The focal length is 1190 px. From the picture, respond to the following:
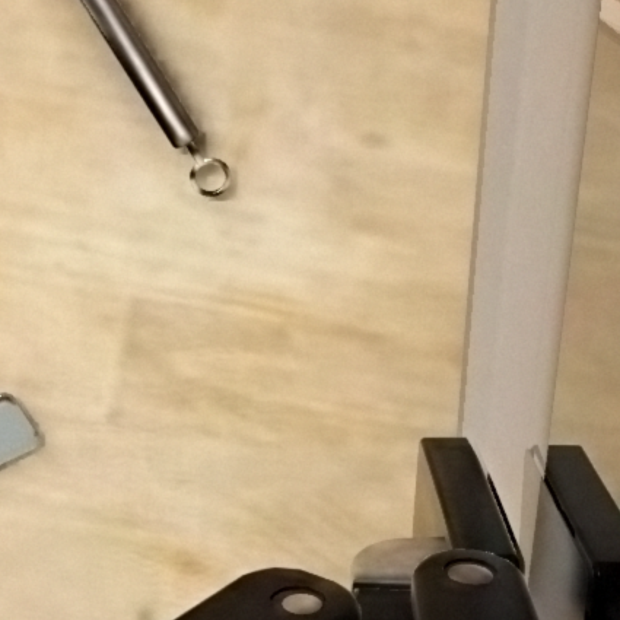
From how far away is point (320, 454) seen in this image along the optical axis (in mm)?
289

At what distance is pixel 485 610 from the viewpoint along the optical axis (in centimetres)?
11.6

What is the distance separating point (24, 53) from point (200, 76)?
36 millimetres

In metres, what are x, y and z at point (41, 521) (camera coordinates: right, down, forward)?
(-0.067, 0.052, 0.291)

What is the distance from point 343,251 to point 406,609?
0.145 metres

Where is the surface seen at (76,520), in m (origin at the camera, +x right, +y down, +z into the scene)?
(-0.058, 0.052, 0.292)

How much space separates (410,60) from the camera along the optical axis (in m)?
0.247

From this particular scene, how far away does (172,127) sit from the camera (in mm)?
242

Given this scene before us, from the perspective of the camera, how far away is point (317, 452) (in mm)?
289

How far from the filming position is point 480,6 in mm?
243

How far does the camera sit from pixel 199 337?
272mm

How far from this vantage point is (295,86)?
0.248 metres

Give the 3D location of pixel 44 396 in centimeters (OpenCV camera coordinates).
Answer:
(-6.2, 2.0, 27.6)

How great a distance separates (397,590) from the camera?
131 mm
